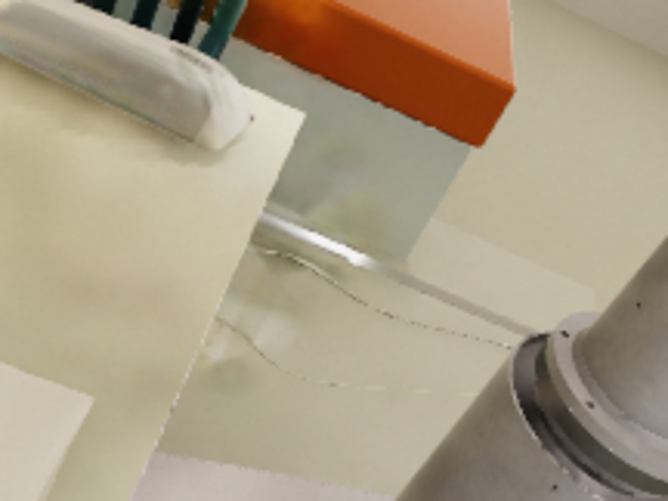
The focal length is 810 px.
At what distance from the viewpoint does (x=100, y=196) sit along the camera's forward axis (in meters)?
0.636

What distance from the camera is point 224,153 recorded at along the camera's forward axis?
75.0 cm

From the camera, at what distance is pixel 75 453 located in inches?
18.12

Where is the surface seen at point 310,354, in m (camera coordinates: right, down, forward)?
(-0.050, 0.219, 1.696)

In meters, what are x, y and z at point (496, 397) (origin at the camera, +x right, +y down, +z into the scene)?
(0.109, 0.100, 0.547)

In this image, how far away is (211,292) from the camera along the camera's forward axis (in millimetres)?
604

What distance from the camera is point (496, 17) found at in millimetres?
2115

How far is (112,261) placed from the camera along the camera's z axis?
587mm

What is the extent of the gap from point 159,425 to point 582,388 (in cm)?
26.3

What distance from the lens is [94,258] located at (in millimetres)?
582

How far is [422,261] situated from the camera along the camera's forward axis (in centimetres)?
212.0
